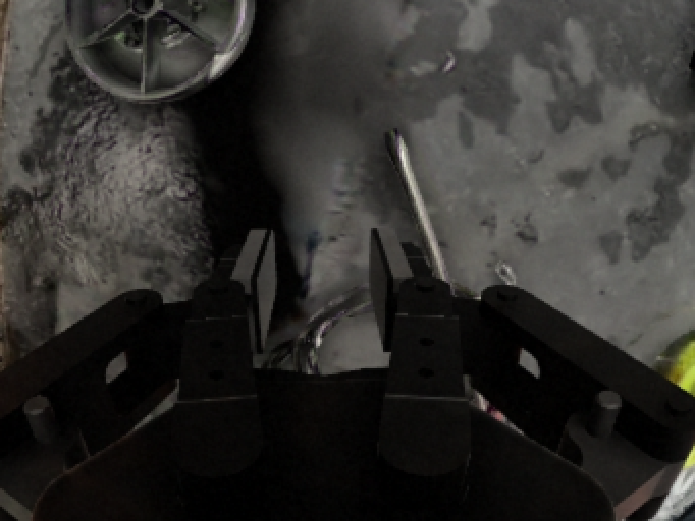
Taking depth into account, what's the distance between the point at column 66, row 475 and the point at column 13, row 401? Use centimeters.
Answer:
The distance is about 2.1 cm.
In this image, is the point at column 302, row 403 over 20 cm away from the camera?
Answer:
No.
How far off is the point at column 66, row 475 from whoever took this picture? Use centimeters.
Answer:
That's 6.3 cm.
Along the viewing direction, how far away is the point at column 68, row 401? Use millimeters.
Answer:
The camera is 84 mm from the point at column 68, row 401.
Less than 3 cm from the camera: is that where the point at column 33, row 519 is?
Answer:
No.
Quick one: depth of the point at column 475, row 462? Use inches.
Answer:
About 2.7 in from the camera.
